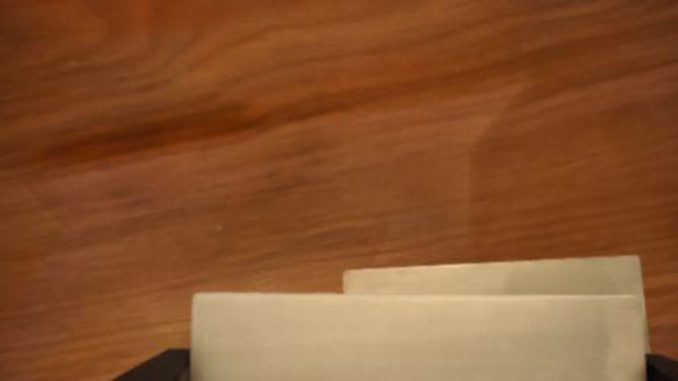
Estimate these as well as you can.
What's the distance to the spot at pixel [625, 339] from the camera position (millimetres)? Answer: I'd say 102 mm.
Which is the closer of the two, the spot at pixel [272, 310] or the spot at pixel [73, 42]? Answer: I'd say the spot at pixel [272, 310].
Tell me if the spot at pixel [203, 20] is nearer to the camera than 100 mm. Answer: No
Find the depth of the spot at pixel [645, 380]. Report lengths in millimetres. Answer: Looks like 101 mm.
please estimate depth for the spot at pixel [278, 28]
Report lengths in millimetres. Answer: That's 253 mm.
The spot at pixel [73, 42] is how far from the spot at pixel [660, 232] (millimetres)? Answer: I get 200 mm.
depth from camera for the spot at pixel [660, 232]
Report lengths in millimetres. Answer: Depth: 245 mm.
